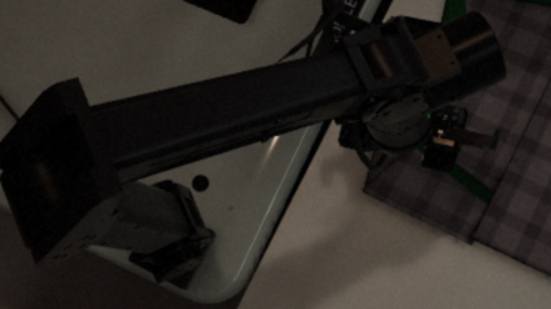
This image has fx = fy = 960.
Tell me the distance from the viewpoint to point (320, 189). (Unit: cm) 102.1 cm
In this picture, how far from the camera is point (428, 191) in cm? 99.5 cm
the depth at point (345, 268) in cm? 100.0 cm
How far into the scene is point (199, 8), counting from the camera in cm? 108.0 cm
